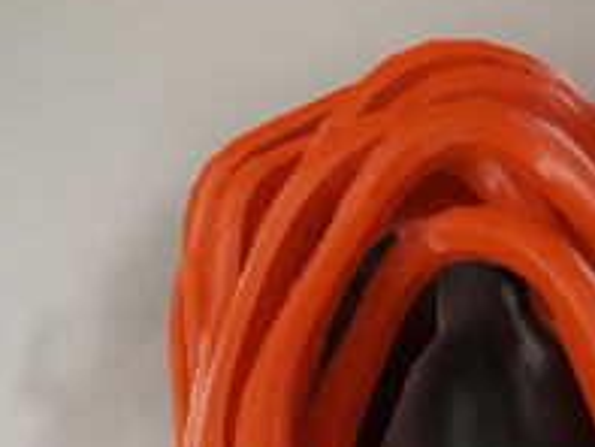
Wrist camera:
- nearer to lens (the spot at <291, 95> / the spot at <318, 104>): the spot at <318, 104>
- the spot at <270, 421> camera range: 14 centimeters
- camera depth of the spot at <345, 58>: 21 centimeters
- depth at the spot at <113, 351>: 19 centimeters
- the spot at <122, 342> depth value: 19 centimeters
